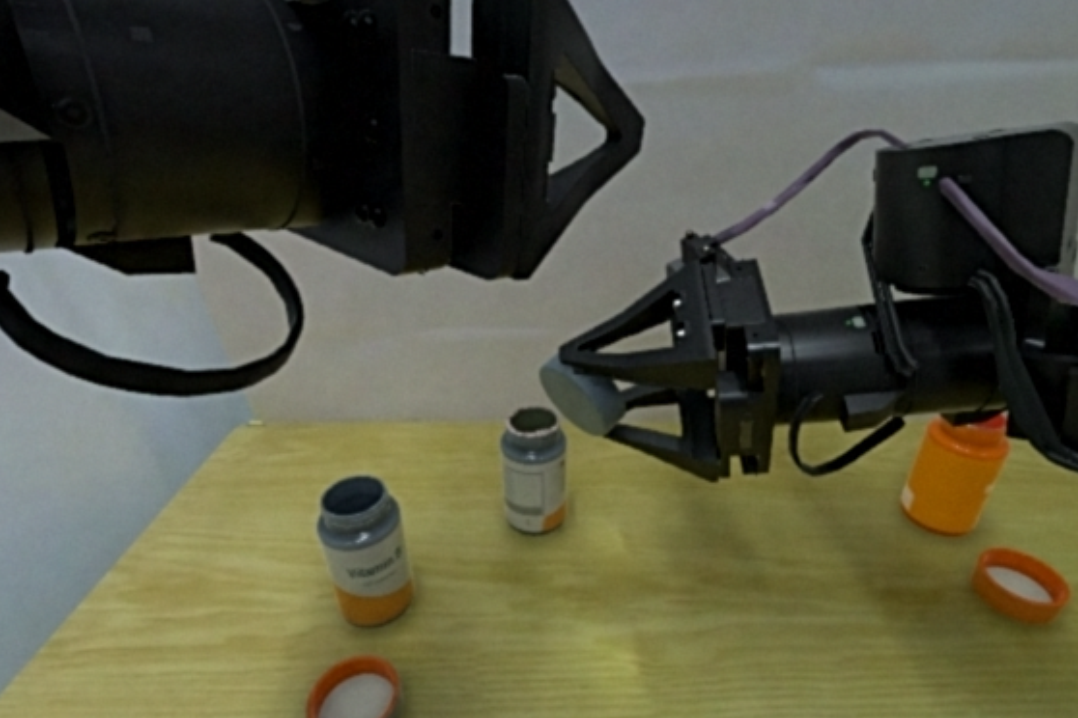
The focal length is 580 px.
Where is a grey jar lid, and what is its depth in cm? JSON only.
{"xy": [586, 402], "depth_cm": 29.5}
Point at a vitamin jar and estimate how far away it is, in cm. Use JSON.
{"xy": [362, 529], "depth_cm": 34.5}
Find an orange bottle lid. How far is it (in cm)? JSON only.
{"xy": [1011, 578], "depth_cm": 40.6}
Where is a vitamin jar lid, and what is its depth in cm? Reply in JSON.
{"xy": [366, 686], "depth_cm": 34.2}
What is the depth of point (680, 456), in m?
0.310
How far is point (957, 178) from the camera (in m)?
0.229
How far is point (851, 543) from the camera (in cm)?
44.1
